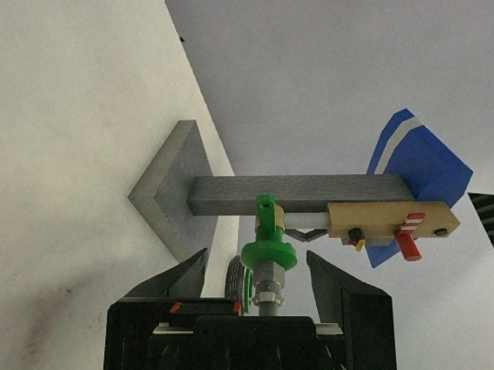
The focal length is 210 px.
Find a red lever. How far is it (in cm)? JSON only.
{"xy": [410, 253], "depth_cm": 21.0}
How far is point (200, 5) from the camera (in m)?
0.303
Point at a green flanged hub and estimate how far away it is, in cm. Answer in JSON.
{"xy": [272, 264], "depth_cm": 20.3}
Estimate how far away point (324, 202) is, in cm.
25.4
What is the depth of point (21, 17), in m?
0.118
